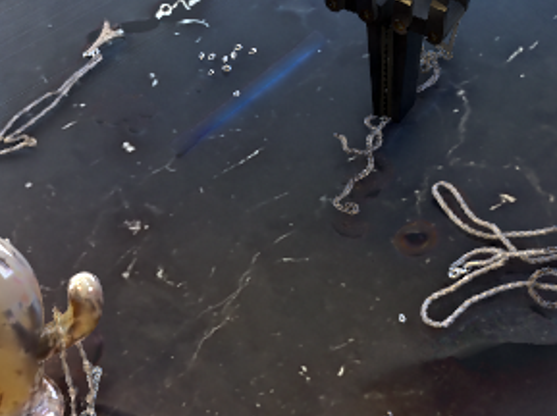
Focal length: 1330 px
The real-world distance between the silver necklace at (64, 87) and the silver rope chain at (494, 264) is approximately 27.9cm.
The real-world distance between pixel (12, 234) and pixel (72, 8) is approximately 19.4cm.
The real-world distance between pixel (529, 52) and pixel (4, 166) is approximately 30.6cm.
The real-world distance between pixel (552, 108) and pixel (112, 108) is approximately 24.8cm.
Comparing the silver necklace at (64, 87) with the silver rope chain at (494, 264), the object at greater depth is the silver necklace.
Measured from the camera, pixel (529, 52) is 77.5cm away.
The distance from the camera to pixel (371, 303) comes out to 64.2cm.
